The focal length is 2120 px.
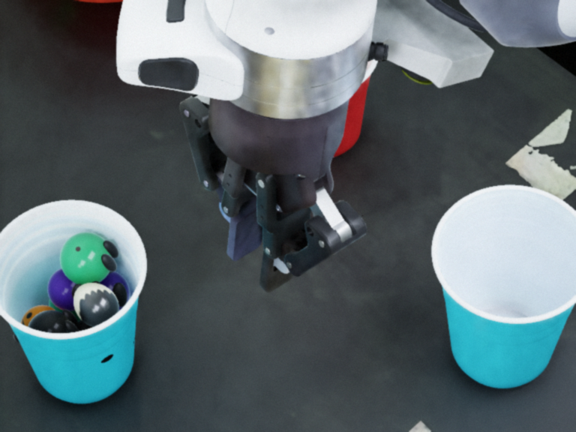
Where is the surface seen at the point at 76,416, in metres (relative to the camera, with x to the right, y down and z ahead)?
(-0.133, 0.126, 1.330)

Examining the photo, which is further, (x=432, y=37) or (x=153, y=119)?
(x=153, y=119)

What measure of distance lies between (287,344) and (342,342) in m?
0.035

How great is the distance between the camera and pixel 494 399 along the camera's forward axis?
4.367 feet

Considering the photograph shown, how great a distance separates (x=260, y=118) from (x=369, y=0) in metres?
0.089

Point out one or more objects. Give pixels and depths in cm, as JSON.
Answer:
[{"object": "empty blue cup", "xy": [505, 310], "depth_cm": 136.4}, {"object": "green ball-shaped toy", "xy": [75, 259], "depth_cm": 127.5}]

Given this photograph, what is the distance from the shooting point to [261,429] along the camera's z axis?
4.340 ft

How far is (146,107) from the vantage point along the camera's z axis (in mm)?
1463

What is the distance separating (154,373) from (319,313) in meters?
0.113

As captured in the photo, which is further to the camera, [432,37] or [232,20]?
[432,37]

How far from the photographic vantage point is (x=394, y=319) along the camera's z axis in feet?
4.478

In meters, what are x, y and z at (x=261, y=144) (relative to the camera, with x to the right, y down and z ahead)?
(-0.014, -0.038, 1.115)

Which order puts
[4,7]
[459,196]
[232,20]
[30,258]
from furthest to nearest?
[4,7] → [459,196] → [30,258] → [232,20]

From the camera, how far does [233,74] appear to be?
42.09 inches

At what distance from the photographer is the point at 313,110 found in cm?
108.6

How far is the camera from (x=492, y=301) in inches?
53.65

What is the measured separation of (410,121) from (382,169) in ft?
0.146

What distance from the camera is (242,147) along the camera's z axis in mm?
1123
